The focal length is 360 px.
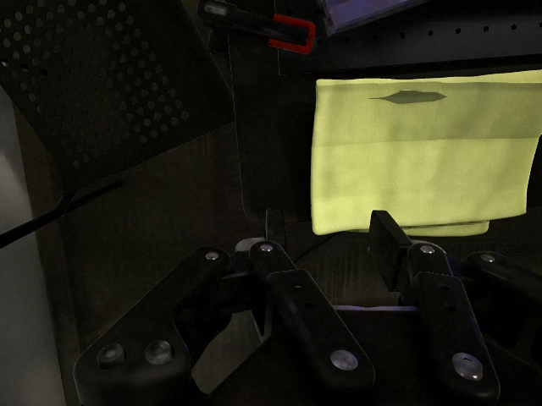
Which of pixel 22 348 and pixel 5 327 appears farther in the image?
pixel 22 348

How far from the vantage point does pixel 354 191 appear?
1.146 ft

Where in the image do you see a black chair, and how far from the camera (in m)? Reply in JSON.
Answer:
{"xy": [207, 80], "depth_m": 0.635}

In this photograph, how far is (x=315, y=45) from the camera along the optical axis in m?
0.321

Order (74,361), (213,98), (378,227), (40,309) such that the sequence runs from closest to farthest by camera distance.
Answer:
(378,227) < (213,98) < (40,309) < (74,361)

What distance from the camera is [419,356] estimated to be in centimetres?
8.3

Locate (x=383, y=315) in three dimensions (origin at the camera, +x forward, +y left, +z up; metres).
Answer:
(0.096, -0.030, -0.030)

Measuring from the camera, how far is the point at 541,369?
10.4 centimetres

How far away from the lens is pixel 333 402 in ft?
0.231

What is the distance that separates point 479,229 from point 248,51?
29.6cm

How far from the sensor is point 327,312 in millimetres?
87

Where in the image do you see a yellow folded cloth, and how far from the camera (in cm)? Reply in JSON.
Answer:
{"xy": [434, 139], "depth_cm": 33.0}

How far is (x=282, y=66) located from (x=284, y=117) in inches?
1.89

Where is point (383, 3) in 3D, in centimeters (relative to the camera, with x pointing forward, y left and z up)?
(27.6, -8.7, 15.4)

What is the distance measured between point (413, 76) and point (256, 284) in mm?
301

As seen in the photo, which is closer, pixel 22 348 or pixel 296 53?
pixel 296 53

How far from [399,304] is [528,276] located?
0.137 feet

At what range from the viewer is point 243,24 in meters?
0.291

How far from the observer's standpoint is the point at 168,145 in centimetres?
64.1
